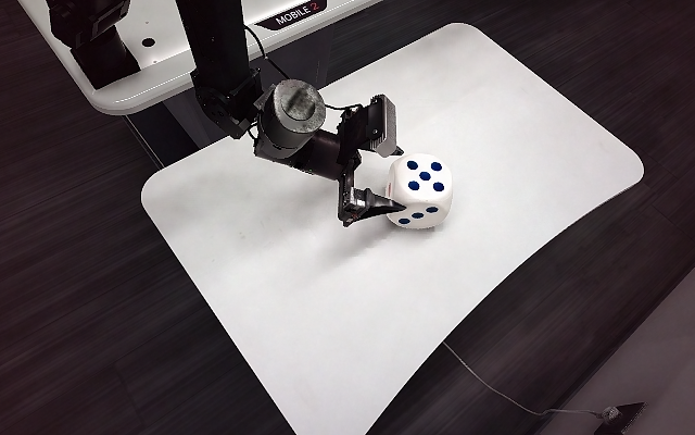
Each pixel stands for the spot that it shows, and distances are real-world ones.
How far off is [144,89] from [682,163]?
190.1 centimetres

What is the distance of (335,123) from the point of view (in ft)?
2.34

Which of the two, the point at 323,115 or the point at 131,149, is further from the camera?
the point at 131,149

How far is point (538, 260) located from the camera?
54.38 inches

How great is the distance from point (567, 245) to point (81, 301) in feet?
4.91

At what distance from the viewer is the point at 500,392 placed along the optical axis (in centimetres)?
117.1

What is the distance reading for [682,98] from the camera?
183.4 centimetres

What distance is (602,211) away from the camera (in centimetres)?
150.1

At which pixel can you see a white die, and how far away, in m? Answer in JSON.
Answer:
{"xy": [421, 182], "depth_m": 0.572}

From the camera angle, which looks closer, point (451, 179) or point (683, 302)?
point (451, 179)

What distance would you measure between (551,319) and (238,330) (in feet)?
3.54

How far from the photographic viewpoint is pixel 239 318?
1.780 feet

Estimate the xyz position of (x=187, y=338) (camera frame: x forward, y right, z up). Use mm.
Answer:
(1158, -436, -330)

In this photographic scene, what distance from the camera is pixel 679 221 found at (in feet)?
4.97

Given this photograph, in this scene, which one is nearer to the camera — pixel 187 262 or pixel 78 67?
pixel 187 262

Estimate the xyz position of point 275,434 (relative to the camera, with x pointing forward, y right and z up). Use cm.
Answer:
(106.8, -18.1, -54.4)

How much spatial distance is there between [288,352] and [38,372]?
3.056 ft

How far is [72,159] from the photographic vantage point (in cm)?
139.2
